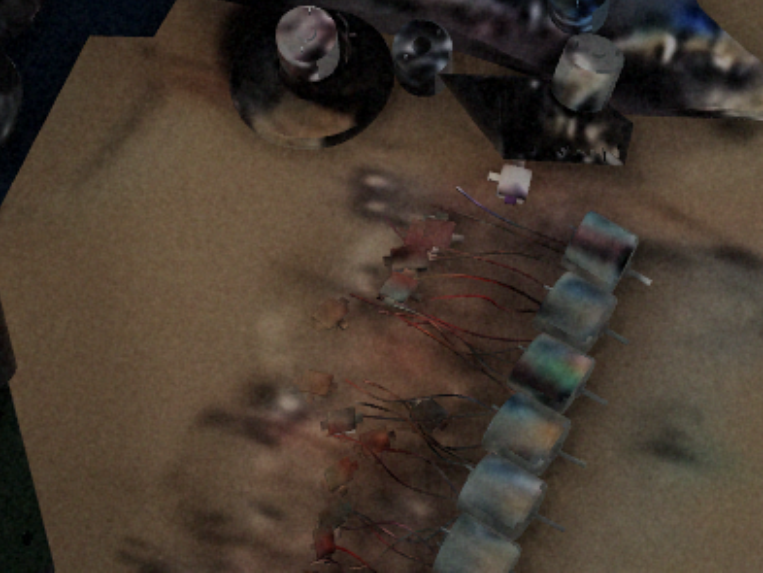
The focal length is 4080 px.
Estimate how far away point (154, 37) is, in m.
1.667
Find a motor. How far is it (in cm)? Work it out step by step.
Position in the image: (579, 59)
Endpoints: (572, 109), (601, 37)
Size in the image = √((601 - 572)² + (109 - 37)²) = 78 px
Real size ≈ 3.2 cm
Depth = focal length · real size / size in the image = 4080 · 3.2 / 78 = 167.4 cm
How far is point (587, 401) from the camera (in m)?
1.594
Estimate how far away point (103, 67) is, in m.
1.662
